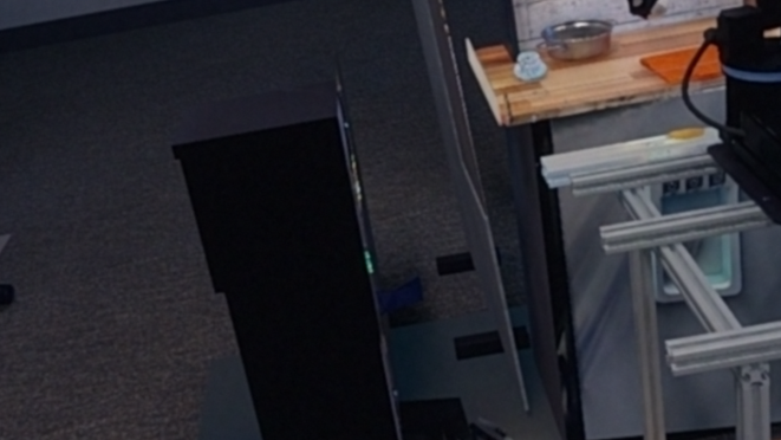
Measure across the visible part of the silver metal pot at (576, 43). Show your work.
Real span: about 8.5 cm
Edges: (544, 40), (610, 40)
Apparent span = 610 - 544 = 66 px
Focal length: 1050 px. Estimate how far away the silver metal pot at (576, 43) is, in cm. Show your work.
Distance = focal length * real span / apparent span = 1050 * 8.5 / 66 = 135.2 cm
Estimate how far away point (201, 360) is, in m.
1.868
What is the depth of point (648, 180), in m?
1.060
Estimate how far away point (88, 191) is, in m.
2.746
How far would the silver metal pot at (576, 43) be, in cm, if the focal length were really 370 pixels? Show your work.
Distance = focal length * real span / apparent span = 370 * 8.5 / 66 = 47.7 cm
